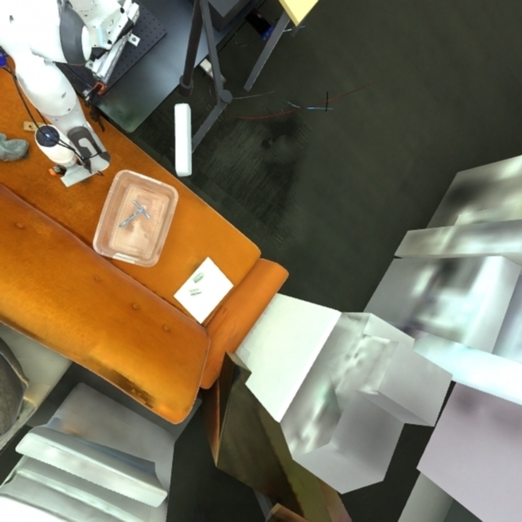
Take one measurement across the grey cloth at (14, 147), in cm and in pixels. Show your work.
True span ≈ 9.2 cm
Edges: (14, 138), (14, 160)
Apparent span = 160 - 138 = 22 px
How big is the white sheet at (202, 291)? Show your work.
True span ≈ 27.6 cm
Edges: (187, 309), (221, 271)
Apparent span = √((221 - 187)² + (309 - 271)²) = 51 px
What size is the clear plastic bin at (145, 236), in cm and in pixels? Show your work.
True span ≈ 40.8 cm
Edges: (122, 260), (150, 177)
Apparent span = √((150 - 122)² + (260 - 177)²) = 88 px
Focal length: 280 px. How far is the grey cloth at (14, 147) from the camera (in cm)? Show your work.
Depth = focal length × true span / apparent span = 280 × 9.2 / 22 = 117.1 cm
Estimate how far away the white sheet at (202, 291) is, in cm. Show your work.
Depth = focal length × true span / apparent span = 280 × 27.6 / 51 = 151.5 cm
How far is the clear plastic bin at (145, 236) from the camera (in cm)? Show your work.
Depth = focal length × true span / apparent span = 280 × 40.8 / 88 = 129.8 cm
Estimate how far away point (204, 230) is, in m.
1.53
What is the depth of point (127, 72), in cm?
112.0
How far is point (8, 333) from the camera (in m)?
1.09
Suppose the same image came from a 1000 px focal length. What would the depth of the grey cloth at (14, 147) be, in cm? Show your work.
Depth = focal length × true span / apparent span = 1000 × 9.2 / 22 = 418.2 cm
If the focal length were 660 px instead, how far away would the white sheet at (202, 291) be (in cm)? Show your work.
Depth = focal length × true span / apparent span = 660 × 27.6 / 51 = 357.2 cm
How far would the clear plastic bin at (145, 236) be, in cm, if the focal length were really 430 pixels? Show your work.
Depth = focal length × true span / apparent span = 430 × 40.8 / 88 = 199.4 cm
